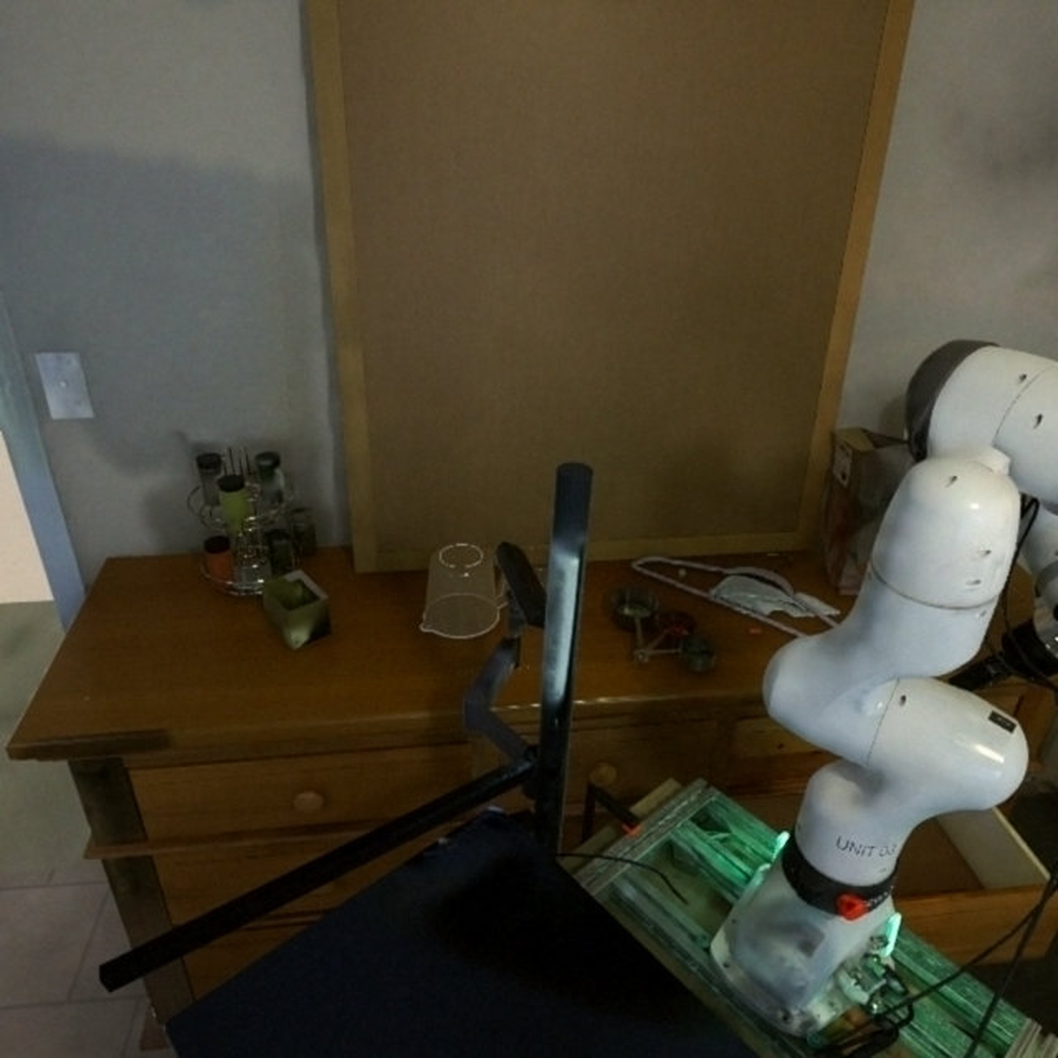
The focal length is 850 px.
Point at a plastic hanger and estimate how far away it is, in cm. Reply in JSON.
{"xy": [825, 619], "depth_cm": 149.7}
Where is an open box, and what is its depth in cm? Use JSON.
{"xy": [298, 617], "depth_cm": 137.7}
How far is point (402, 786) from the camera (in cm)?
140.0
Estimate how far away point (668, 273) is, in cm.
142.7
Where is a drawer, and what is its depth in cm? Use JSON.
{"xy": [210, 787], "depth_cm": 134.4}
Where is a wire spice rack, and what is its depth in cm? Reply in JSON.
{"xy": [248, 579], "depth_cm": 156.0}
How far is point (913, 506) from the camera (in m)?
0.714
